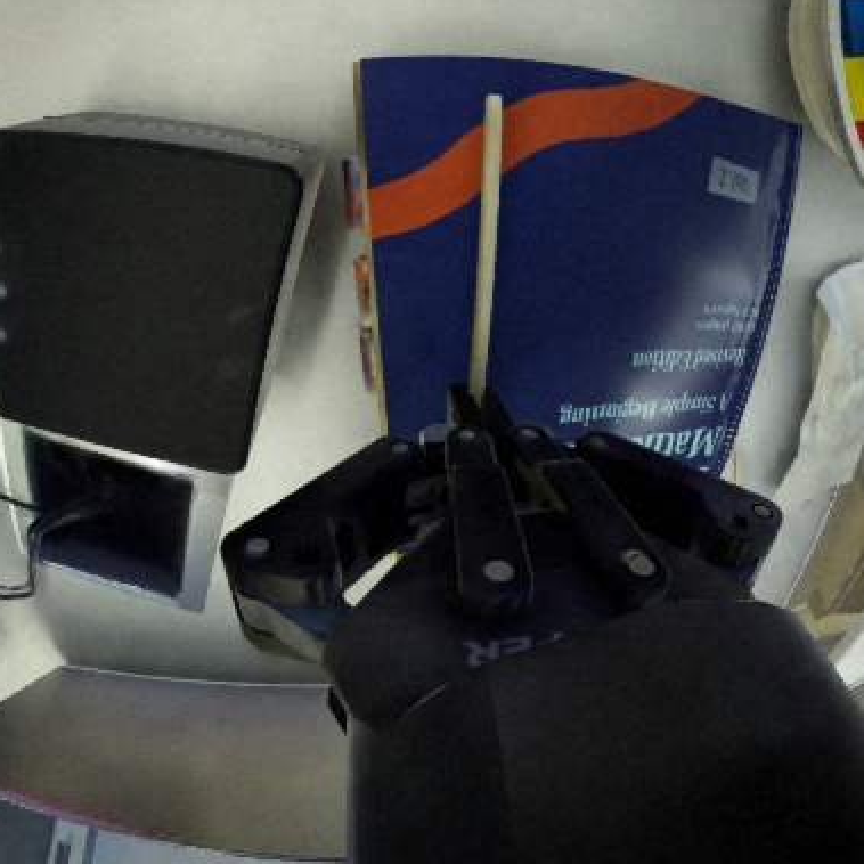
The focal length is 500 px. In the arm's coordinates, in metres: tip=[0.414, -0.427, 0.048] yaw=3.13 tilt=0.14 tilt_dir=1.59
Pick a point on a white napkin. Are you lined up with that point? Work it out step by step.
White napkin: at (842, 388)
Spot straight below the gripper: (458, 377)
Offset right in the image ~ 0.277 m
Offset up in the image ~ -0.024 m
Image right, in the arm's axes = (cos(yaw), sin(yaw)) = (cos(3.13), sin(3.13)) = (-1.000, 0.012)
Image up, in the arm's axes = (-sin(yaw), cos(yaw)) = (-0.012, -1.000)
Move = offset right * image right + offset up * image up = 0.277 * (-1.000, 0.012) + (-0.024) * (-0.012, -1.000) = (-0.277, 0.027) m
Target = tip + move = (0.414, -0.427) + (-0.277, 0.027) = (0.137, -0.400) m
Distance to move = sqrt((-0.277)**2 + 0.027**2) = 0.278 m
Lined up (within 0.02 m)? 0.278 >= 0.02, so no
